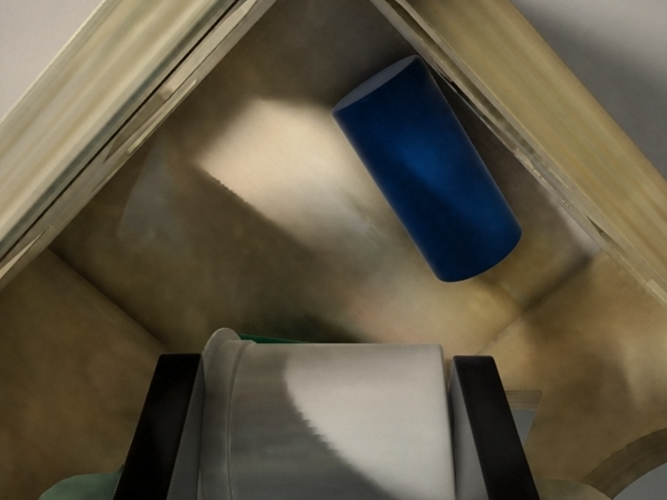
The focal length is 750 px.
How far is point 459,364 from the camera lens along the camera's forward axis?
12.7 centimetres

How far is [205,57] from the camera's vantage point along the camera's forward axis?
0.141m

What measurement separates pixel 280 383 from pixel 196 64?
0.061m

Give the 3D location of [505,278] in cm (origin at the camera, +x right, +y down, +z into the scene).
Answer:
(5.4, 0.9, 23.7)

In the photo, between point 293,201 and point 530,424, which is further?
point 530,424

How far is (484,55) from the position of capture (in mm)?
98

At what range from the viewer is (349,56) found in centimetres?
21.4

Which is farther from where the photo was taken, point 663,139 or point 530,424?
point 530,424

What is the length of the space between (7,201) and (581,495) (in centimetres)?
8.5

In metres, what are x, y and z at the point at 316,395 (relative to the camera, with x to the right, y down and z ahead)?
(-0.003, 0.026, 0.132)

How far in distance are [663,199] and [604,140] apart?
1.2cm

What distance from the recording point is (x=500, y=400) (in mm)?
119

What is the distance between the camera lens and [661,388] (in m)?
0.171

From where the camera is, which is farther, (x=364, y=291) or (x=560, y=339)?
(x=364, y=291)

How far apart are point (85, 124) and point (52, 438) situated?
0.370ft

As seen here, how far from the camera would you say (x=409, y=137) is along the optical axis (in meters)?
0.194

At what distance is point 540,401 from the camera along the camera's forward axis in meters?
0.201
